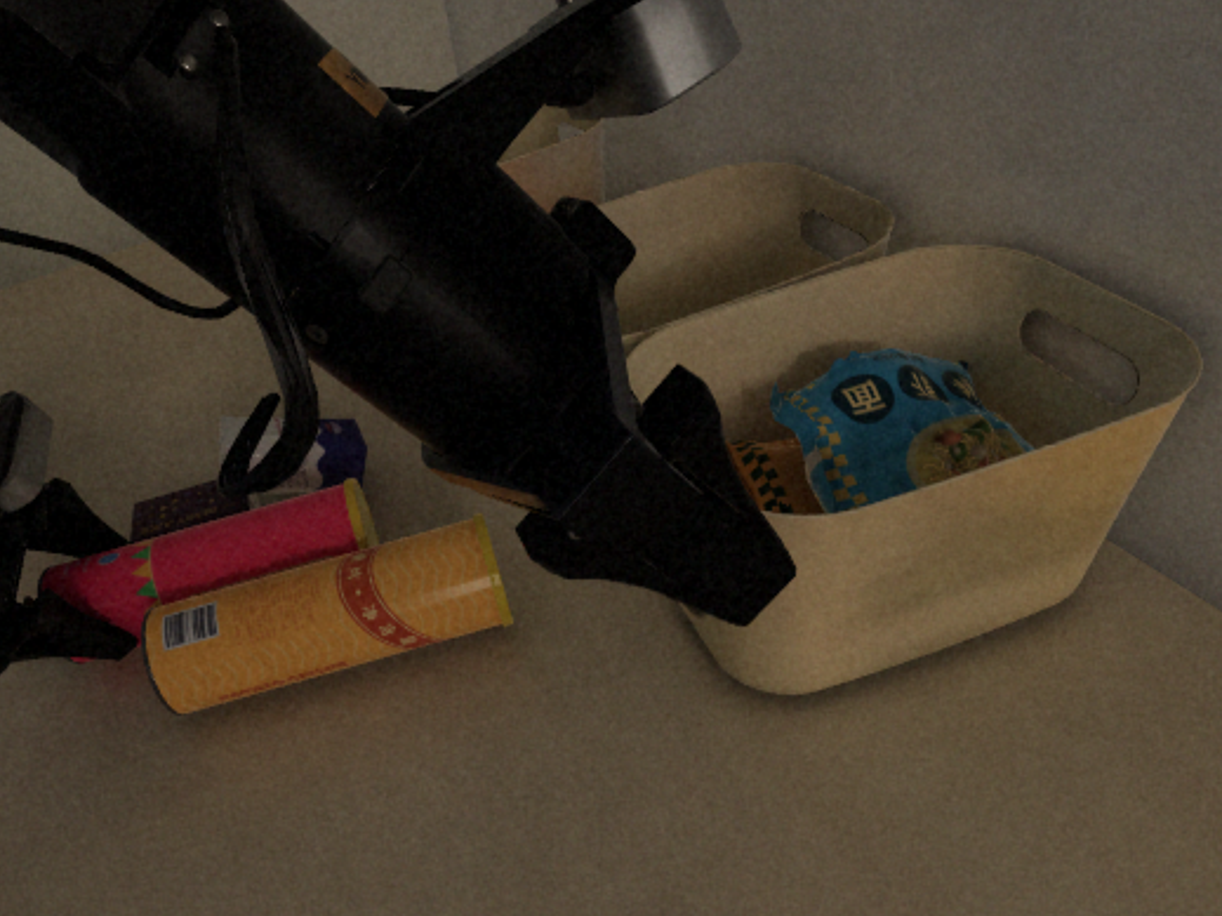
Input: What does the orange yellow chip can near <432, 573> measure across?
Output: Around 2.5 inches.
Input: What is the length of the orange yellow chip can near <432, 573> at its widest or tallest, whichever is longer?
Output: Around 7.9 inches.
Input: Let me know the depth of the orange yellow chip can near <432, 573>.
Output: Around 18.9 inches.
